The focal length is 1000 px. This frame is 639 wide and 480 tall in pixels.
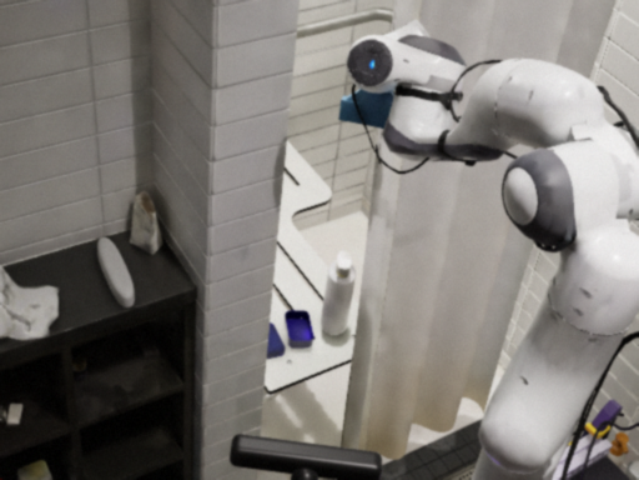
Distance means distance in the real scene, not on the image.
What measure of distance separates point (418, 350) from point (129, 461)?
73.4cm

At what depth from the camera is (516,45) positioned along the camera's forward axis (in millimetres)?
2007

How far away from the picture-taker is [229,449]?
2319 mm

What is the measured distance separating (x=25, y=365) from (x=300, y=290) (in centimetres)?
74.1

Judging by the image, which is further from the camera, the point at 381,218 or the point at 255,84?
the point at 381,218

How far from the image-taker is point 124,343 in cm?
221.3

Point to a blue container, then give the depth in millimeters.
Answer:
[303, 339], 2454 millimeters

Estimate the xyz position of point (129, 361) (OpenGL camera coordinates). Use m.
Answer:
(-0.414, -0.265, -2.175)

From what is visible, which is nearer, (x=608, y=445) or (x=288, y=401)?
(x=608, y=445)

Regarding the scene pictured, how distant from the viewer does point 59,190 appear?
1901 mm

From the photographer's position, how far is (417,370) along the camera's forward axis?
2.488m

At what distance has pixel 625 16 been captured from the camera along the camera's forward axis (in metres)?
2.236

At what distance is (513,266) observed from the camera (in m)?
2.549

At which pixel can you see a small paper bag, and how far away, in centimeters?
[144,230], 198.8 centimeters

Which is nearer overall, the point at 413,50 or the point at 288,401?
the point at 413,50

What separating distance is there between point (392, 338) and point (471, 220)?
35.5 cm

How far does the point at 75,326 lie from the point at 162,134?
394 mm

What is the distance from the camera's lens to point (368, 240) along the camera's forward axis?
79.93 inches

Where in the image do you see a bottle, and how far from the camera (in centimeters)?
[336,315], 242.6 centimeters

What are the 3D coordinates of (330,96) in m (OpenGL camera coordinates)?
(0.033, 0.448, -3.134)
